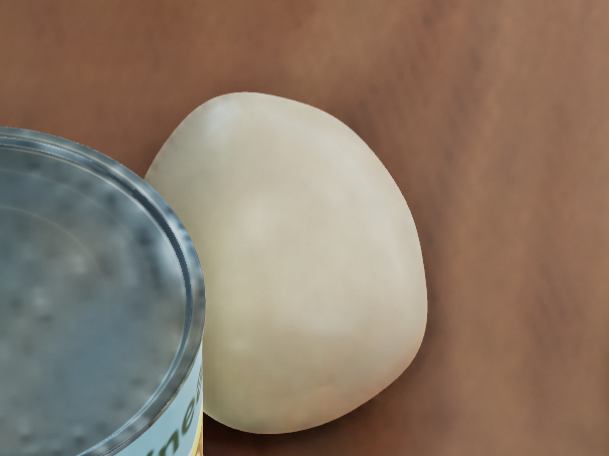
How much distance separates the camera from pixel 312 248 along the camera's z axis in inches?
22.25

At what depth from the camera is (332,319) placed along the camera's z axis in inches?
22.17

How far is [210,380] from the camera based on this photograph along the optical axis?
0.565 meters

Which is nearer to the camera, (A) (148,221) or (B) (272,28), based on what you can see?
(A) (148,221)

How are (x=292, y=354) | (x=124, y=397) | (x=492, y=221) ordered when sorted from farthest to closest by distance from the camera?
1. (x=492, y=221)
2. (x=292, y=354)
3. (x=124, y=397)

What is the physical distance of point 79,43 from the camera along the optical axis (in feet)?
2.087

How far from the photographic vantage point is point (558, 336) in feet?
1.960

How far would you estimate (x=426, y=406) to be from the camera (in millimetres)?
588

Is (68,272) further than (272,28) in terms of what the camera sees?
No

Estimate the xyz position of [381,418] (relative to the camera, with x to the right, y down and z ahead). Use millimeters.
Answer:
(12, 29, 587)

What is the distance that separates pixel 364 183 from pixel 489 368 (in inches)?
1.54

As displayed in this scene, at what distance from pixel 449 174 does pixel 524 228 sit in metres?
0.016

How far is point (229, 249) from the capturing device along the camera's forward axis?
0.566 metres

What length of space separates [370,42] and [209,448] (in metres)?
0.088

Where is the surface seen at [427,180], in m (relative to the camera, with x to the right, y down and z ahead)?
(0.020, -0.008, 0.618)

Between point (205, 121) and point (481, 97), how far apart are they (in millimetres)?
64

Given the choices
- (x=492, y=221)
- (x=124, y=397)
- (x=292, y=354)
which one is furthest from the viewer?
(x=492, y=221)

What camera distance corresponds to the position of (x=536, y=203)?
615mm

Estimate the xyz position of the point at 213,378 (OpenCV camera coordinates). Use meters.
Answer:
(-0.013, 0.022, 0.565)

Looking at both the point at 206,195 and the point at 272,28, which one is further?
the point at 272,28

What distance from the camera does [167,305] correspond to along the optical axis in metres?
0.533

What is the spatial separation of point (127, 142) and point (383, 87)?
0.043 metres
